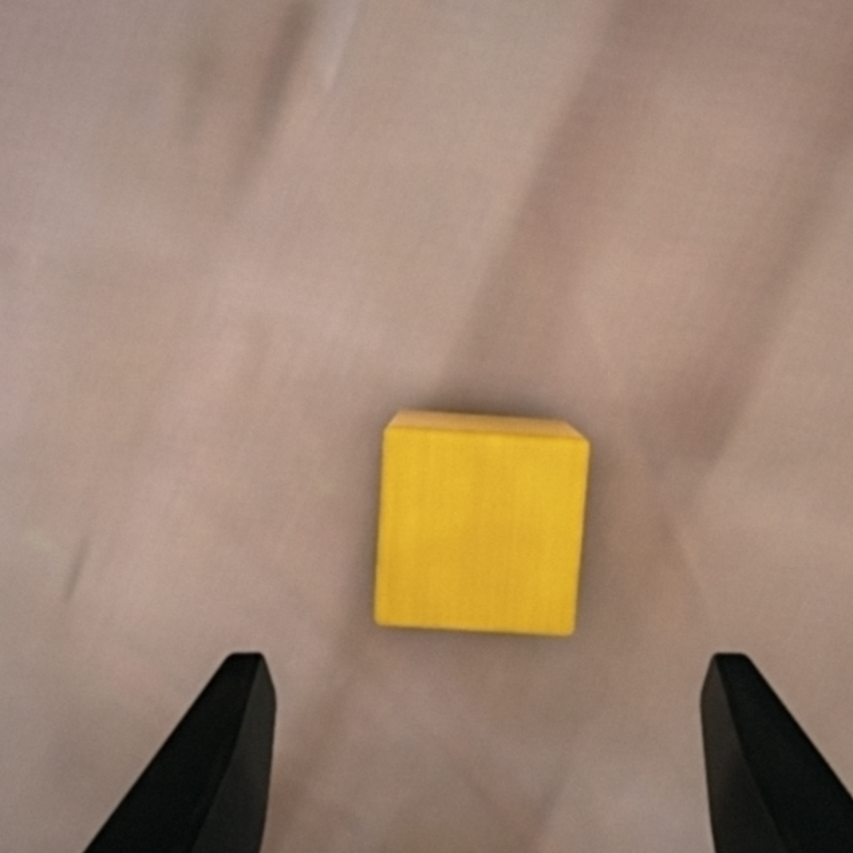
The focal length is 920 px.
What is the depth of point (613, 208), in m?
0.157
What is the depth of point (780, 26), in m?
0.154
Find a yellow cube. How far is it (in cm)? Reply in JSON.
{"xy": [446, 502], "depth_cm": 13.4}
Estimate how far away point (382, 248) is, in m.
0.157
